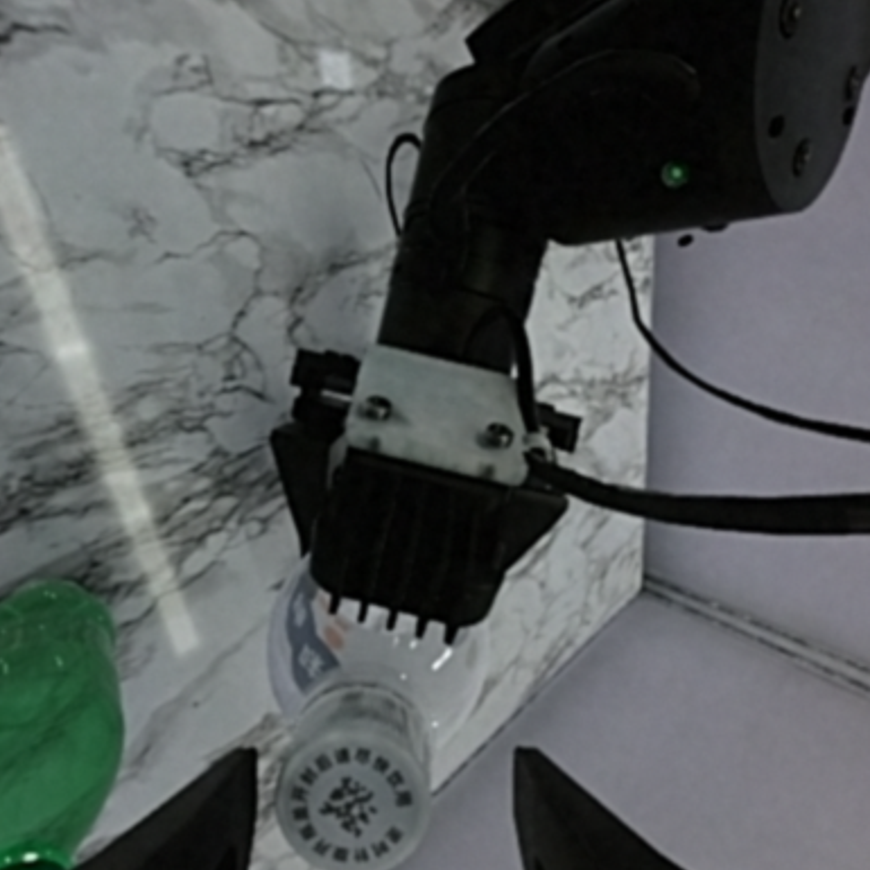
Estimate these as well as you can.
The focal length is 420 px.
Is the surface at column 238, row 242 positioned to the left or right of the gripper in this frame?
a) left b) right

a

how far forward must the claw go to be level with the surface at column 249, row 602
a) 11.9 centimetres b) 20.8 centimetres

b

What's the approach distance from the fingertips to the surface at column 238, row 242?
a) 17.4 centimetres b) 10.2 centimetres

a

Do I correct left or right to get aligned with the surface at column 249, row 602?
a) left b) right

a

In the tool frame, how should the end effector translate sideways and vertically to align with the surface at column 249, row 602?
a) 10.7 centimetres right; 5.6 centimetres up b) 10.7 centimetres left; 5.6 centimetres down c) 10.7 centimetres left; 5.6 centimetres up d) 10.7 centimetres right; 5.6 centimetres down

b

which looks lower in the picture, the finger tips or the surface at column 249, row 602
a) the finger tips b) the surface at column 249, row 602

a

